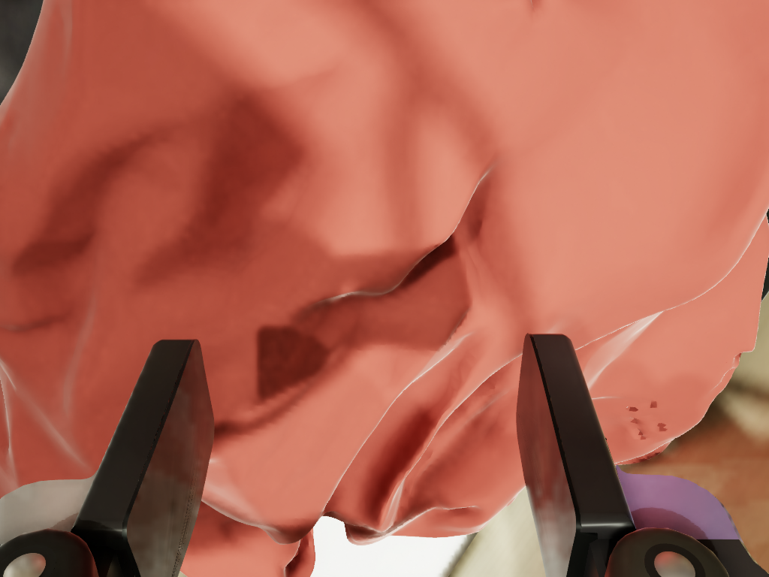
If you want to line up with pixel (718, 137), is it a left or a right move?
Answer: Pixel (718, 137)? right.
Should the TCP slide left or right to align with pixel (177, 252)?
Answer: I'm going with left.
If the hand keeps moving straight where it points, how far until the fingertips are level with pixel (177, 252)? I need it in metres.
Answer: That'd be 0.030m.
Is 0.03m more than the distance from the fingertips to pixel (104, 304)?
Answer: Nope
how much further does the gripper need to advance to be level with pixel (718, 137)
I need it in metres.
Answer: Roughly 0.054m.
